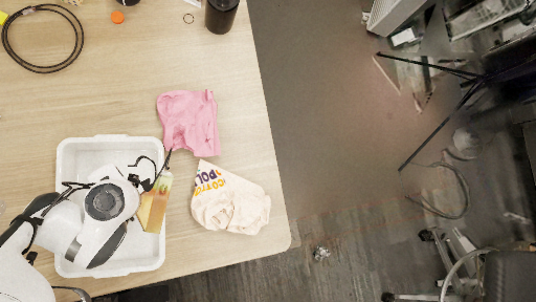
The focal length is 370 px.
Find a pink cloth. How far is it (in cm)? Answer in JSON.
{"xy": [195, 121], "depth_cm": 110.5}
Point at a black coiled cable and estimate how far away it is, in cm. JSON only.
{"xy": [16, 15], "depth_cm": 107.2}
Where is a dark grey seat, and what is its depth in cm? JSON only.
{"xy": [505, 278], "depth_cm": 149.0}
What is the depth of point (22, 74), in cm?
106.4
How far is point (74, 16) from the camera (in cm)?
111.2
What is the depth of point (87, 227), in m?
0.680
